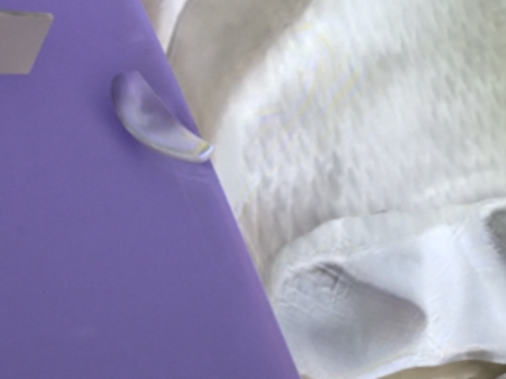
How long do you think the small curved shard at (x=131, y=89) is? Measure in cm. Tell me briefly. Approximately 3.2cm.
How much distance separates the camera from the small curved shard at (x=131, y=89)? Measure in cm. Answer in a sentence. That's 16.4cm.
